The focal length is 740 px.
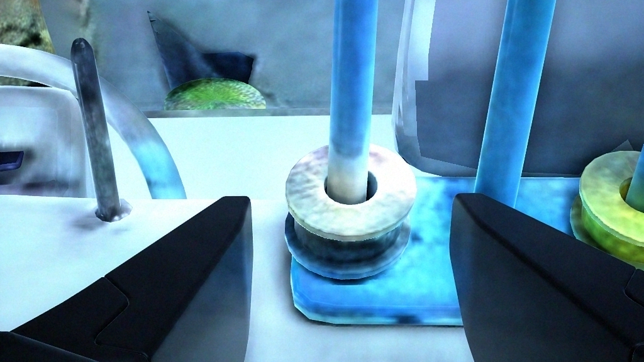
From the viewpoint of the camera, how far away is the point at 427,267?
130 millimetres

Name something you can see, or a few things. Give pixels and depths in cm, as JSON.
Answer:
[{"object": "bobbin", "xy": [356, 232], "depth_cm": 11.9}]

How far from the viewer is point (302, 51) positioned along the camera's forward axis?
814mm

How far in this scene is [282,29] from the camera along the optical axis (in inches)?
31.51

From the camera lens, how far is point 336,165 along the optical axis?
12.3 cm

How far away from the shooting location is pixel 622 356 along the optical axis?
63 millimetres

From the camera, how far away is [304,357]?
0.122 metres

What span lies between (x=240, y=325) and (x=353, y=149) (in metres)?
0.037

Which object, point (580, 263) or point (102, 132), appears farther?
point (102, 132)

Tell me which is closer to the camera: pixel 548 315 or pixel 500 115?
pixel 548 315

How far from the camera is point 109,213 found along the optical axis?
14.7 cm

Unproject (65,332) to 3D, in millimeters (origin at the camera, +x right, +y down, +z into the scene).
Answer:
(-22, 13, 64)

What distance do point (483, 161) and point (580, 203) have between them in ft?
0.087

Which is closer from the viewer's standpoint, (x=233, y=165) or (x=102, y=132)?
(x=102, y=132)

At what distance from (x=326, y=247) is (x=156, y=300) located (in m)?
0.056

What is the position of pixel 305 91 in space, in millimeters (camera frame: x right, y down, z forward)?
(-18, -101, 836)

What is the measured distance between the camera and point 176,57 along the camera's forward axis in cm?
76.4

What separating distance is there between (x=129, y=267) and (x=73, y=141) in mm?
103
